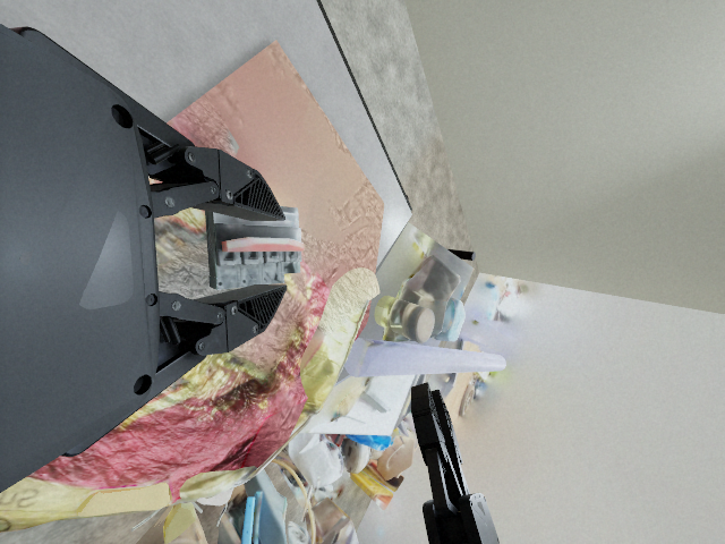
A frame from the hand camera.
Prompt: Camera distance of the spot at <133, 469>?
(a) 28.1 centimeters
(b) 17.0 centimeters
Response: (a)

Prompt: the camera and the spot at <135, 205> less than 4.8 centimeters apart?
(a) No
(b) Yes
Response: (a)

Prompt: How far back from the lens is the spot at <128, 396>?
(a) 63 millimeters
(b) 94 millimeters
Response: (a)

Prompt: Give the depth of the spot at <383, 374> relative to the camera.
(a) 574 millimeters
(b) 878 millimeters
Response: (a)

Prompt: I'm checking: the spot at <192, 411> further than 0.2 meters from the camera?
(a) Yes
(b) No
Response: (a)

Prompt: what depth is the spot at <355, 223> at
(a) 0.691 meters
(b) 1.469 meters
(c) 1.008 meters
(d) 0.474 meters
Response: (d)

